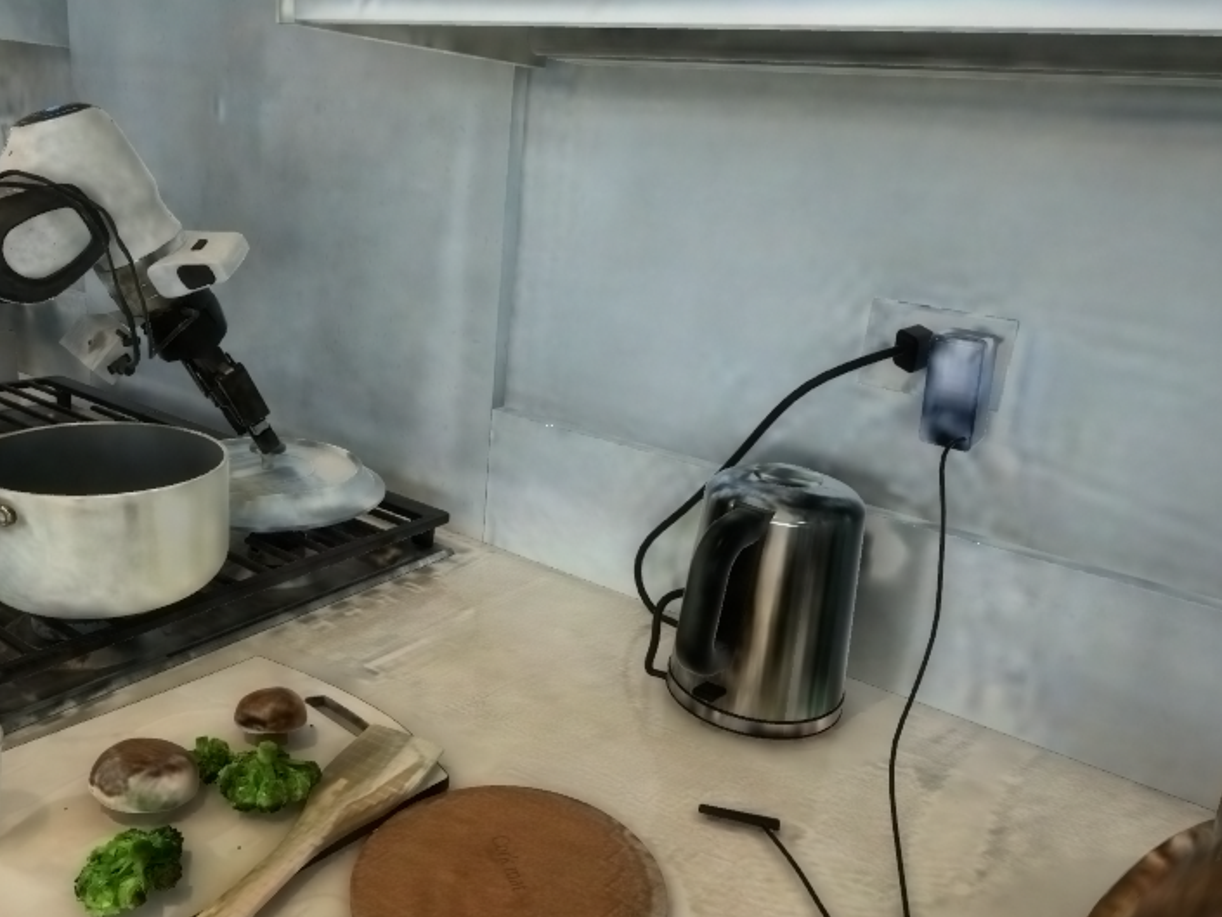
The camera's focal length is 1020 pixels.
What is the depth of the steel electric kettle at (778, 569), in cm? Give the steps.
Real span ≈ 20.0 cm
Endpoints: (747, 720), (801, 466)
Span in pixels = √((801 − 747)² + (720 − 466)²) = 260 px
Depth = focal length × real span / span in pixels = 1020 × 20.0 / 260 = 78.5 cm
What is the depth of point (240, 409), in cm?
96.5
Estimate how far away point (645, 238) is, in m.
0.945
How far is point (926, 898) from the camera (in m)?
0.630
